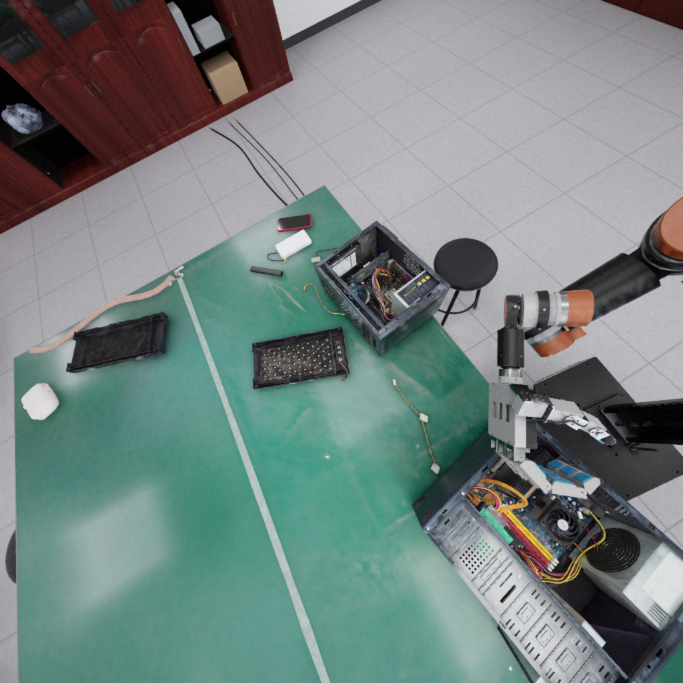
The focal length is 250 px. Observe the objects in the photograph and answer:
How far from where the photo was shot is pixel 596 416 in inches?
42.14

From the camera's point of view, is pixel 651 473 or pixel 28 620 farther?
pixel 651 473

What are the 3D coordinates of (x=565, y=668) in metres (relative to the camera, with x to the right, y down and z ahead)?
(0.426, 0.623, 0.473)

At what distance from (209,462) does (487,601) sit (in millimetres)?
841

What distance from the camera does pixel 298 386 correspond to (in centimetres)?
89.8

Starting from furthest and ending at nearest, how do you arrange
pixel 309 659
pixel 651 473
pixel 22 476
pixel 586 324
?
pixel 651 473 → pixel 22 476 → pixel 309 659 → pixel 586 324

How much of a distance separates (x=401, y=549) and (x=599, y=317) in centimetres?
80.3

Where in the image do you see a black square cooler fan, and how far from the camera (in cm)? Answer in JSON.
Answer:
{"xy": [556, 529], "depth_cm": 60.7}

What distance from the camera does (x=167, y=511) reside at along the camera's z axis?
81.8 centimetres

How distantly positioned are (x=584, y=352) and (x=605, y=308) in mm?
1257

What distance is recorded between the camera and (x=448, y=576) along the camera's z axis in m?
0.669

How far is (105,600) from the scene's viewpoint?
759 mm

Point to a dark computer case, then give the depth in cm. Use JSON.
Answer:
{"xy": [393, 313], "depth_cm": 87.3}

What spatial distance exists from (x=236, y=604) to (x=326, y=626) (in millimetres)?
265

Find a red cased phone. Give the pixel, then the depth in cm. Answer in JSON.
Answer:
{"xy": [293, 225], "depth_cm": 113.9}

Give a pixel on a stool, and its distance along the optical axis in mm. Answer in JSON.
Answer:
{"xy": [477, 261], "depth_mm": 1288}

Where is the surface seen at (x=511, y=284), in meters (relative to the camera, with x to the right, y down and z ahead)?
(1.177, -0.394, 1.713)

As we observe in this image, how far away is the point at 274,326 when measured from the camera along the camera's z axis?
992 millimetres

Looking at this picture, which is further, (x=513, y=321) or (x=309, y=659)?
(x=309, y=659)

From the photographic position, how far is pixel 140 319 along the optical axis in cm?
106.6

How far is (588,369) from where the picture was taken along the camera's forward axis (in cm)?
114.8
